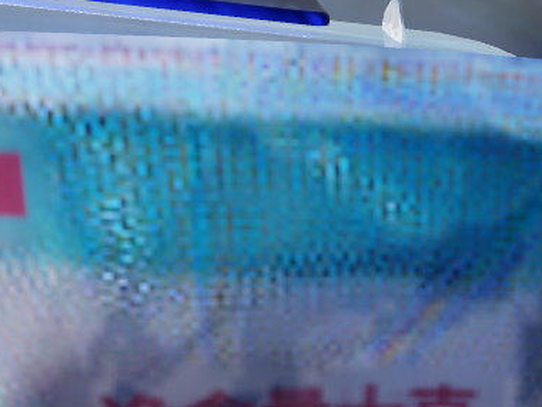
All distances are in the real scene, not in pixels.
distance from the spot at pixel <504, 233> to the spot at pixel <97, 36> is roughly 5.0 cm
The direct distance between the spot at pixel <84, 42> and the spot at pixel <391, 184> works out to 3.7 cm.
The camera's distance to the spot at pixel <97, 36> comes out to 8.1 cm.
